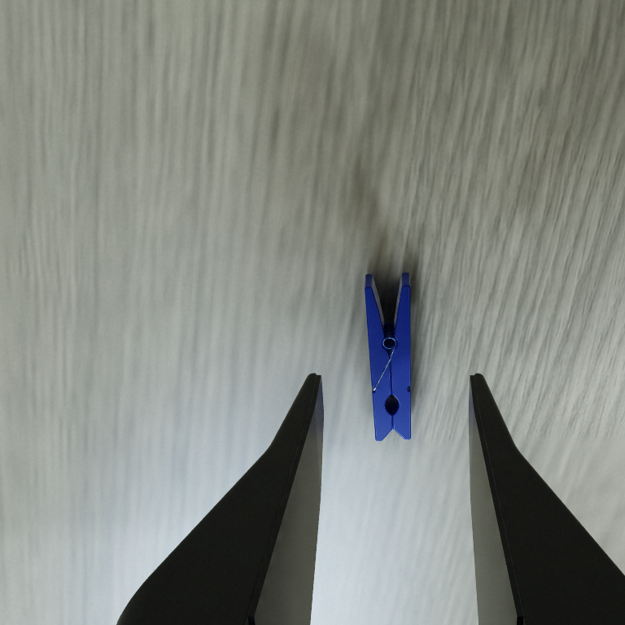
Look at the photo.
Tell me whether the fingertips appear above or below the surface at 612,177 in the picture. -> below
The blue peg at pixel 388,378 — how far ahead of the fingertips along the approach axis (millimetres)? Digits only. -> 16
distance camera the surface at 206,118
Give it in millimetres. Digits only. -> 187
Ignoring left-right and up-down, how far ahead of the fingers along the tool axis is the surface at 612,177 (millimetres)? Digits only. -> 27
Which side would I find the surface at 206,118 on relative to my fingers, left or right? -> left
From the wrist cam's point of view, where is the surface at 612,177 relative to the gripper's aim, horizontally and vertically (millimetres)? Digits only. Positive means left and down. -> -50, -43
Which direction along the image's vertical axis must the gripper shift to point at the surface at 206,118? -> up
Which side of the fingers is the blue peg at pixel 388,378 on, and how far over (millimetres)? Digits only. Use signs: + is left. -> 2
